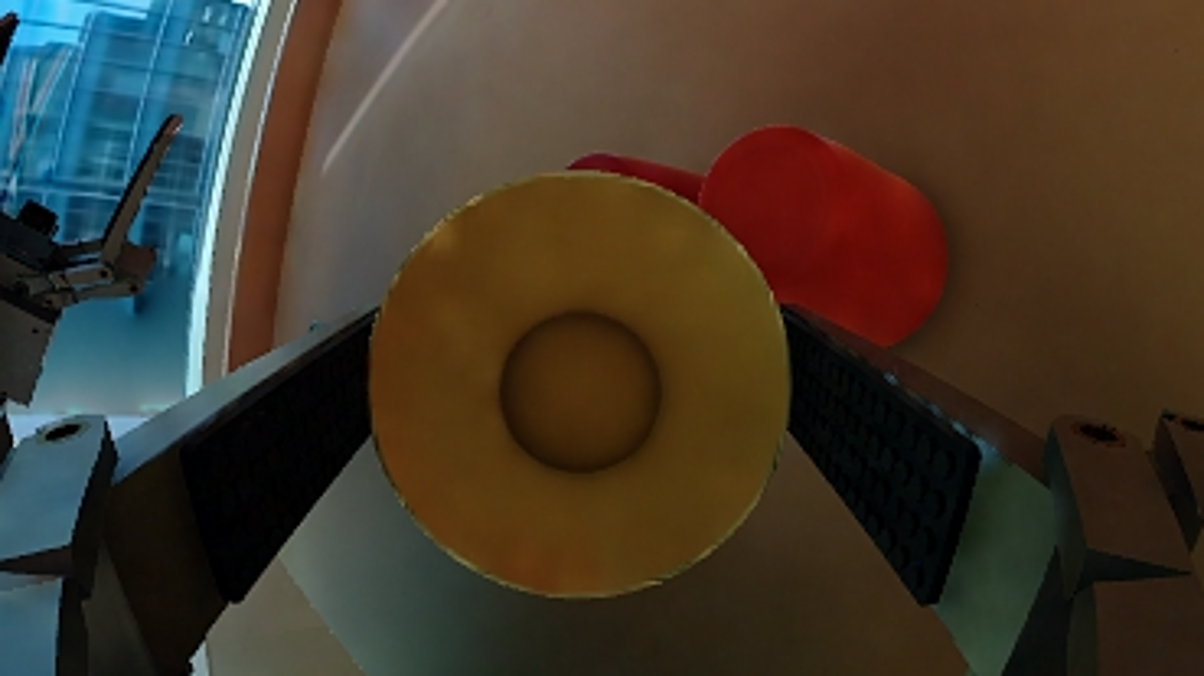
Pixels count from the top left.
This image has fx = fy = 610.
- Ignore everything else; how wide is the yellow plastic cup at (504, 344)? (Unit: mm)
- Roughly 79 millimeters.
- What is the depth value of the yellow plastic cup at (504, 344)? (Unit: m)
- 0.180 meters.
